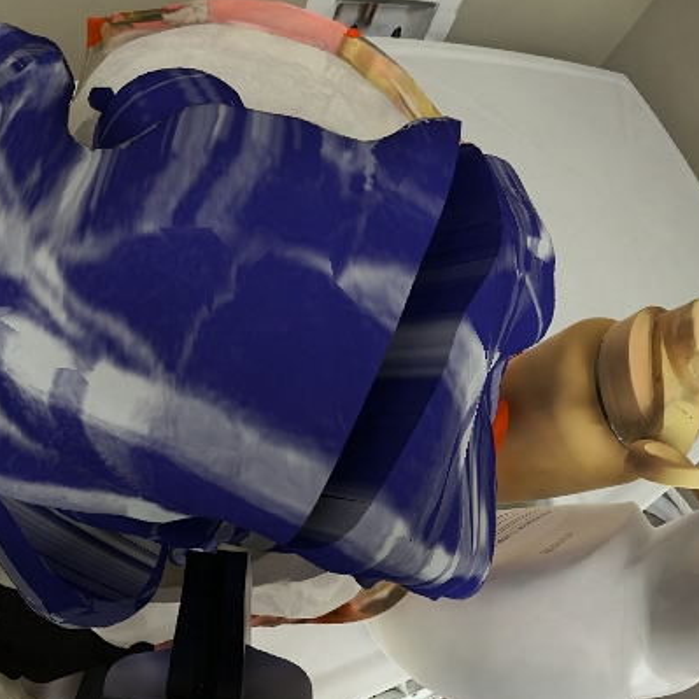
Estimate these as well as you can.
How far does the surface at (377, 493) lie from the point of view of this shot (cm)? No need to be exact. 7 centimetres
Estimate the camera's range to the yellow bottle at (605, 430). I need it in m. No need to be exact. 0.21 metres
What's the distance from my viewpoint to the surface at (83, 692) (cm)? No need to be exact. 24 centimetres
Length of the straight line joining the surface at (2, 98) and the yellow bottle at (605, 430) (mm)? 252 millimetres
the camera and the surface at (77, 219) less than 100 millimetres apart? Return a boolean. true
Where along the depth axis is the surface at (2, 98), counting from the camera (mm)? 74 millimetres
